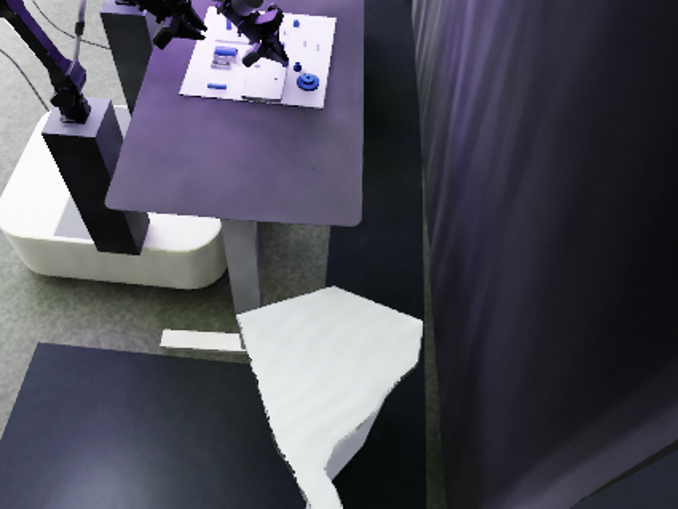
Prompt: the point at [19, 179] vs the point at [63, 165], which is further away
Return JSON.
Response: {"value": "point at [19, 179]"}

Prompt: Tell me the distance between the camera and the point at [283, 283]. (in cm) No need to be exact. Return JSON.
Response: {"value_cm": 227}

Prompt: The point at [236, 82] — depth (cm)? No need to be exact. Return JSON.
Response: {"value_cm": 161}

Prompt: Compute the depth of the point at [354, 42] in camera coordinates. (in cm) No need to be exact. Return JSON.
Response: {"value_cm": 173}

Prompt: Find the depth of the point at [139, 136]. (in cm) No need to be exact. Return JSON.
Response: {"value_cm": 149}

